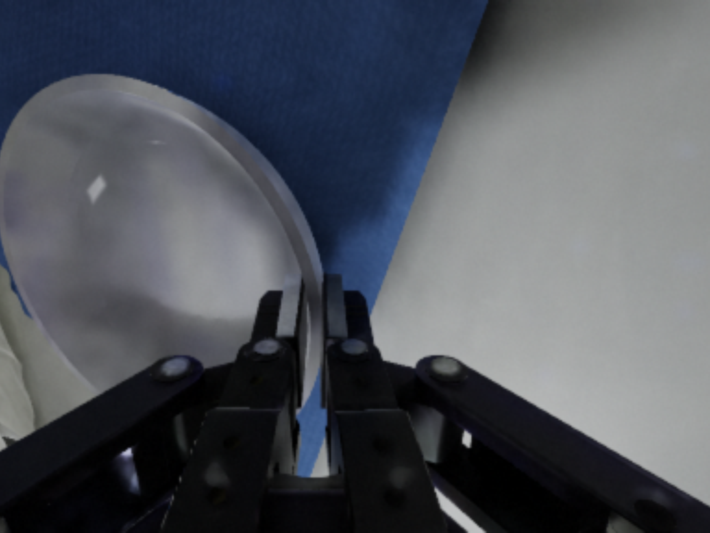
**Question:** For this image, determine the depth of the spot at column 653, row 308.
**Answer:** 140 mm.

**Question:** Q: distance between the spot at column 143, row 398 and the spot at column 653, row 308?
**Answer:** 141 mm.

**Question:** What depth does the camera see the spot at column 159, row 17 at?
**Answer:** 153 mm.

